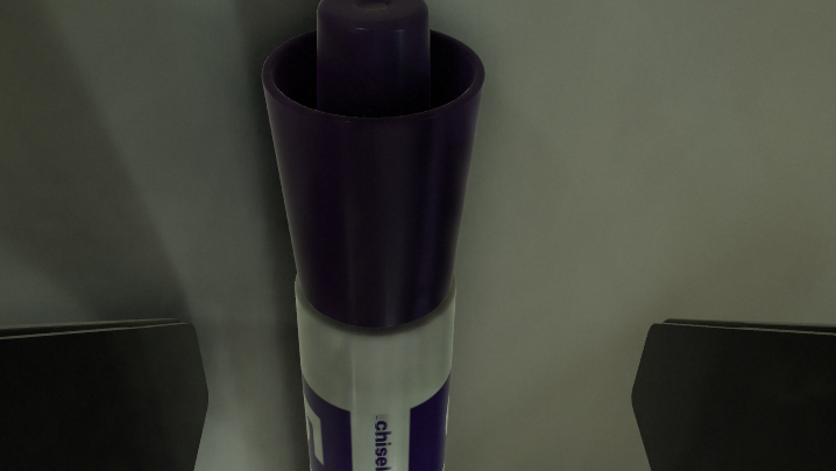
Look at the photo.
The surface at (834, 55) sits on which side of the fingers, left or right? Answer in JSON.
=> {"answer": "right"}
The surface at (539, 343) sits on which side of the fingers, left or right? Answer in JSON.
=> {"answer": "right"}
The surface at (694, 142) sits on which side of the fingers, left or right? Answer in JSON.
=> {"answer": "right"}
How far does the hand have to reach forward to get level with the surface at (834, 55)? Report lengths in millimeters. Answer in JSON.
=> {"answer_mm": 53}
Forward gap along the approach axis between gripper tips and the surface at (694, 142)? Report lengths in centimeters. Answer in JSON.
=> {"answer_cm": 3.9}
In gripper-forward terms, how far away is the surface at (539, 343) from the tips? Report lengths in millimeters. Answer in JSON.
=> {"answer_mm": 27}
